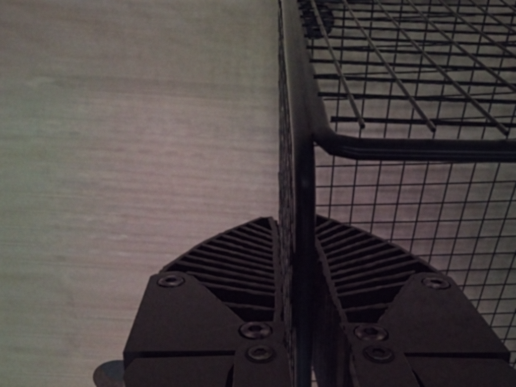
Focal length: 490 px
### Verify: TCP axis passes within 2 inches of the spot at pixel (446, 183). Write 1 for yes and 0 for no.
0

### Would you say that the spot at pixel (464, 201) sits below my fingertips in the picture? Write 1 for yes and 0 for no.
0.

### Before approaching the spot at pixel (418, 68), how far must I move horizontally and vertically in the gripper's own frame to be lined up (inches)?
Move 2.7 inches to the right and 2.1 inches up.

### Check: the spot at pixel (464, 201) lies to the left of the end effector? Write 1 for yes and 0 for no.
0

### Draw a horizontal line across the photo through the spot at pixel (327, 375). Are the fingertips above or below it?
In the photo, the fingertips are above the spot at pixel (327, 375).

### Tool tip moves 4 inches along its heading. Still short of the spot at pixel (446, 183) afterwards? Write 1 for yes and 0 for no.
1

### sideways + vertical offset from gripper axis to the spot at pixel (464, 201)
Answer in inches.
The in-plane displacement from the gripper axis to the spot at pixel (464, 201) amounts to 4.2 inches to the right and 0.8 inches down.

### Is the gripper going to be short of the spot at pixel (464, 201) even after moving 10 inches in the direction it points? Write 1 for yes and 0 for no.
0

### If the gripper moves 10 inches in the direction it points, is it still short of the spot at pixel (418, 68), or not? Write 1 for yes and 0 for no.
0

